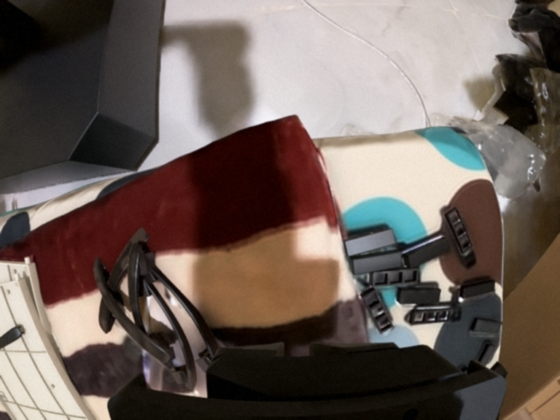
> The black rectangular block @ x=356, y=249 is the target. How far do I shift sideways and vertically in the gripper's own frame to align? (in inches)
right by 2.1, then up by 2.2
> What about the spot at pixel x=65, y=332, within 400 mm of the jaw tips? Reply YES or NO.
YES
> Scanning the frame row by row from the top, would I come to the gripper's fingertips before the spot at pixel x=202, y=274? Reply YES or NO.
NO
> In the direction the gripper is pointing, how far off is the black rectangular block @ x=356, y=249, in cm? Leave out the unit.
7.0
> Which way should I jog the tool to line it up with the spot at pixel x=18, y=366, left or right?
left
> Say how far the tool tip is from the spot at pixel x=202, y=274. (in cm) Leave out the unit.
9.1
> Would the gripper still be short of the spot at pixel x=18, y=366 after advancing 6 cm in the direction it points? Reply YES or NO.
YES
